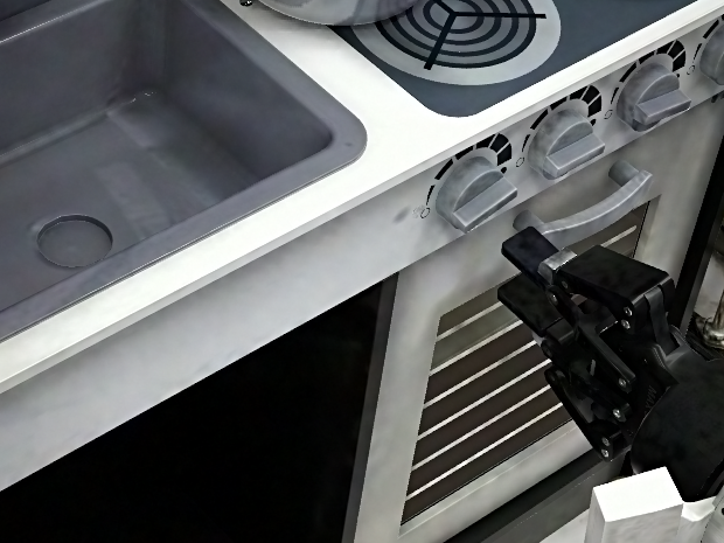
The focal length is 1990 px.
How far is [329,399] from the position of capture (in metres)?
1.175

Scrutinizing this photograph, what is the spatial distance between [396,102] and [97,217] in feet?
0.553

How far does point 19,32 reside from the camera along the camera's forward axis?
103.0 centimetres

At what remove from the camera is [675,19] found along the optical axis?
1.100 meters

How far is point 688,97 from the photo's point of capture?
1.143m

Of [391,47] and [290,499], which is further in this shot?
[290,499]

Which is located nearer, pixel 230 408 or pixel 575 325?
pixel 575 325

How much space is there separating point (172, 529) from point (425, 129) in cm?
46.1

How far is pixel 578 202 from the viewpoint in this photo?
47.04 inches

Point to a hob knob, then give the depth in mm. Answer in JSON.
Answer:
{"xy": [477, 188], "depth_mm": 1055}

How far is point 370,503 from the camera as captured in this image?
126.2cm

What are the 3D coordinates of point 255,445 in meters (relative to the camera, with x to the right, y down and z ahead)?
(-0.068, 0.111, 1.274)

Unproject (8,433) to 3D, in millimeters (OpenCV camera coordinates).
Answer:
(-164, 75, 925)

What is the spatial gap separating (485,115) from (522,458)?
1.367 ft

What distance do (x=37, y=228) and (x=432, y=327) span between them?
0.256 m

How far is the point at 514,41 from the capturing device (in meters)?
1.071

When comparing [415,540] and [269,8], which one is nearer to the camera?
[269,8]

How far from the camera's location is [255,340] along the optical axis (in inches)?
40.29
